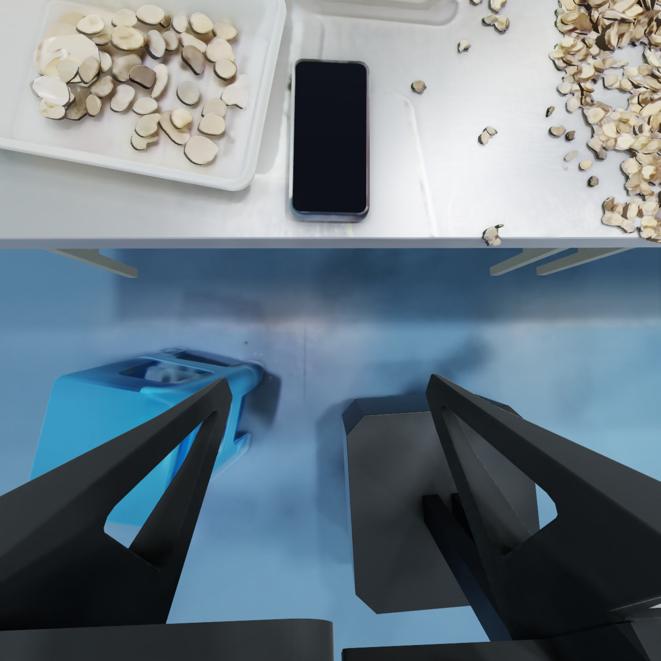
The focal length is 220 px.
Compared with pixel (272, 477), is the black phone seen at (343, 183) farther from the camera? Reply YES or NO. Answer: NO
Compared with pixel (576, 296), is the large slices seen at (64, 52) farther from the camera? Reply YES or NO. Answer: NO
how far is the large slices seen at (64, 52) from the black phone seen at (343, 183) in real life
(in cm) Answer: 29.7 cm
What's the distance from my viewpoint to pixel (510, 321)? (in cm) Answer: 99.7 cm
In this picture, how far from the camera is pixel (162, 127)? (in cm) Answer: 22.0 cm
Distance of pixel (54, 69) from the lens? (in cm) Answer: 21.0 cm
